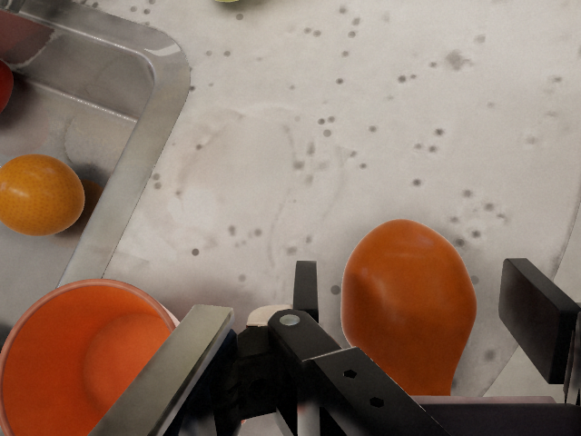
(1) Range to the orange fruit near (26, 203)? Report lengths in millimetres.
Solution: 237
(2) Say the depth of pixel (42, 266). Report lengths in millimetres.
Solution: 270
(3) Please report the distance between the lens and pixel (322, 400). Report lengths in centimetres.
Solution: 9.2
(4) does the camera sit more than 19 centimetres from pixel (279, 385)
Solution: No
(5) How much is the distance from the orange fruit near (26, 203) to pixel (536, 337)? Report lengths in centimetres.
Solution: 22.1
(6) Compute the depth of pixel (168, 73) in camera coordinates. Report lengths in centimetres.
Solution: 21.4
